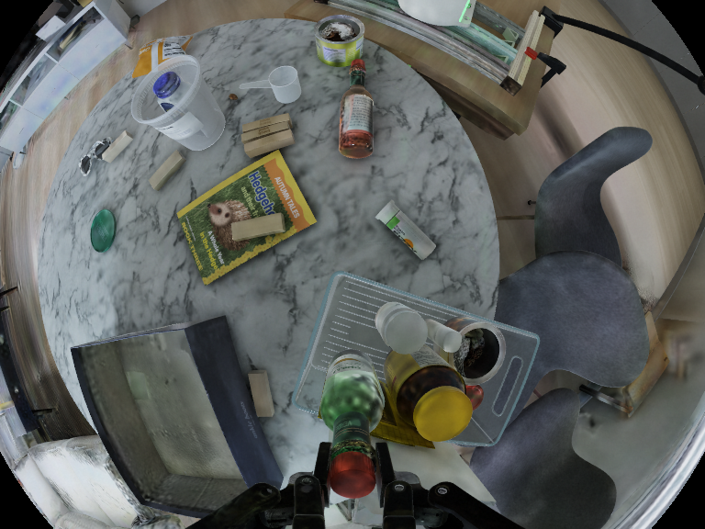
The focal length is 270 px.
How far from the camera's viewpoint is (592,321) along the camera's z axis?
1.543 ft

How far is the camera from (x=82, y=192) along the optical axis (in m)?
0.380

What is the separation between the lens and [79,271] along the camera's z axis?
1.226 feet

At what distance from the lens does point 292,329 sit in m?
0.380

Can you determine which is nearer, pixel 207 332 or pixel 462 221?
pixel 207 332

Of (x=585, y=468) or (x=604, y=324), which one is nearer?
(x=604, y=324)

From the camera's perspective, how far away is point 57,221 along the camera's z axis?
37.6 centimetres

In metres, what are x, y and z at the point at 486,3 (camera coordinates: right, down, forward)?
(0.369, -0.721, 0.447)

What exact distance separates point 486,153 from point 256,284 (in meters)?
1.255

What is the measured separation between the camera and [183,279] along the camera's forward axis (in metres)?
0.379

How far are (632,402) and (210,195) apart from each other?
6.021ft

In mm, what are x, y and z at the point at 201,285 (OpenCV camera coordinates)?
(-233, 32, 379)

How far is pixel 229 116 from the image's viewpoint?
391 millimetres

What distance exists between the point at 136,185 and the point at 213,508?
0.577 metres

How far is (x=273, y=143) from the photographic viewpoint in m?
0.367

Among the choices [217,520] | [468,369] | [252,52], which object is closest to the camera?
[217,520]

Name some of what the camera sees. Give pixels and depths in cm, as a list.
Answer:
- green bottle (354, 388): 18.4 cm
- paperback book (211, 249): 37.3 cm
- block (258, 145): 36.3 cm
- white measuring scoop (291, 89): 35.9 cm
- chair (567, 199): 68.1 cm
- dark blue box (190, 410): 36.8 cm

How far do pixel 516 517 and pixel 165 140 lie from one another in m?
1.492
